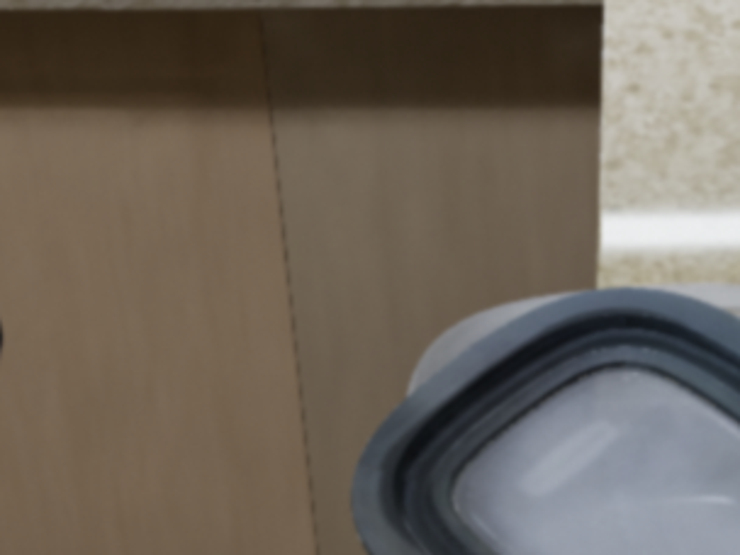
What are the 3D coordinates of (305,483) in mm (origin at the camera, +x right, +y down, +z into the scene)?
(-30, 97, 2717)

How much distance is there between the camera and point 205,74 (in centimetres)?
251.3

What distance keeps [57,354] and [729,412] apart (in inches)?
24.54

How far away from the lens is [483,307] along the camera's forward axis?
8.594 feet

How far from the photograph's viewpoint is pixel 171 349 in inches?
104.33

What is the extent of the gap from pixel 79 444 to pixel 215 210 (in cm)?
17.8

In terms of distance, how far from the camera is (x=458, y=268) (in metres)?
2.600

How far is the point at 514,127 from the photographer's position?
2530 millimetres

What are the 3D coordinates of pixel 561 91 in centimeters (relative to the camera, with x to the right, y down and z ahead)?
(8.3, -8.1, 251.2)

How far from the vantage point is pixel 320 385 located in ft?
8.742

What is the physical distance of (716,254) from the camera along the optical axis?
2270 mm

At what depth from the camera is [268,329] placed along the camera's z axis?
103.82 inches

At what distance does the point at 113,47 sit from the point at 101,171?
3.13 inches

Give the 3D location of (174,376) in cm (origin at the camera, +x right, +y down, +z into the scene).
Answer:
(-9.0, 4.5, 266.4)

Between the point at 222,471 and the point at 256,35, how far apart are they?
294 millimetres

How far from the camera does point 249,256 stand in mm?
2600
